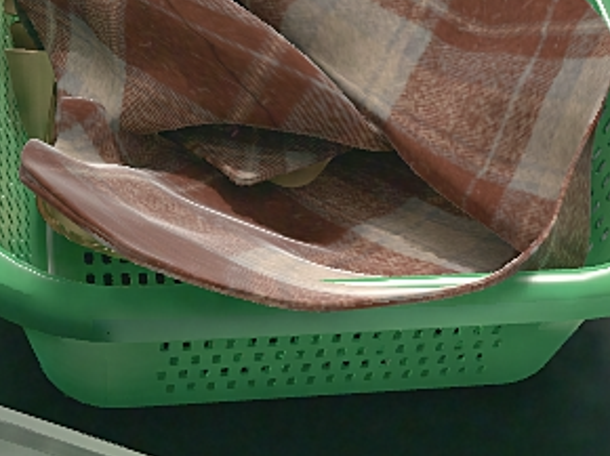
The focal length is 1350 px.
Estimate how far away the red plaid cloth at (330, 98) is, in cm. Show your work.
Actual size: about 20.6 cm
Endpoints: (56, 98), (605, 98)
Apparent size = 605 - 56 = 549 px
Distance from the camera = focal length * actual size / apparent size = 1350 * 20.6 / 549 = 50.7 cm
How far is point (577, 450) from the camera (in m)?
0.52
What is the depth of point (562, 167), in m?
0.51
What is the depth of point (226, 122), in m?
0.53
